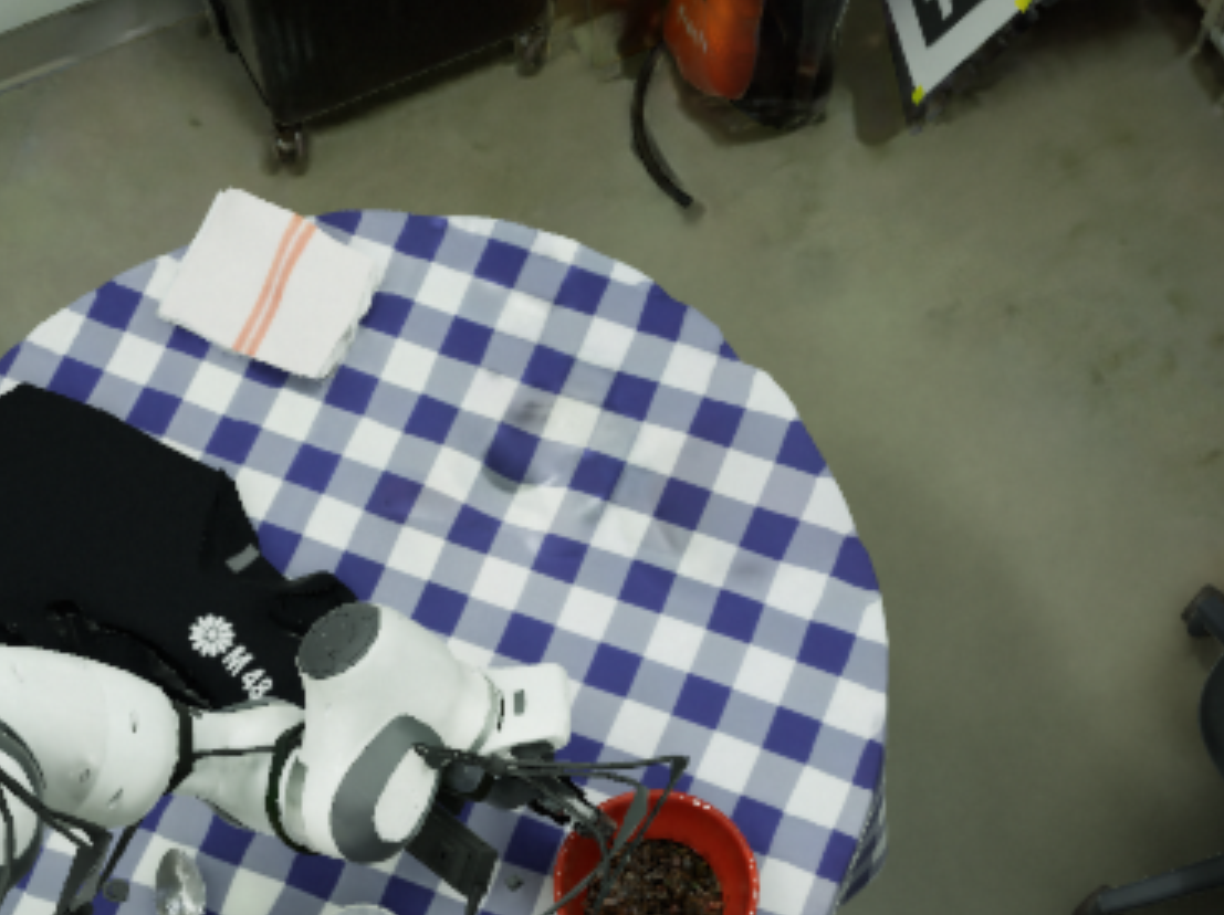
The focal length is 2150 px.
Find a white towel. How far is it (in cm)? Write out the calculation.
Location: (227, 283)
Edges: (189, 246), (354, 329)
Size in pixels = √((354 − 189)² + (329 − 246)²) = 185 px
True size ≈ 18.0 cm
Depth = focal length × true size / size in pixels = 2150 × 18.0 / 185 = 209.2 cm
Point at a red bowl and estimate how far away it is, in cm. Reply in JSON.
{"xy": [678, 810], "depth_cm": 176.5}
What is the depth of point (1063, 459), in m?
2.758
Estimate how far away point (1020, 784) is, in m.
2.596
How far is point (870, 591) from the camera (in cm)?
189.4
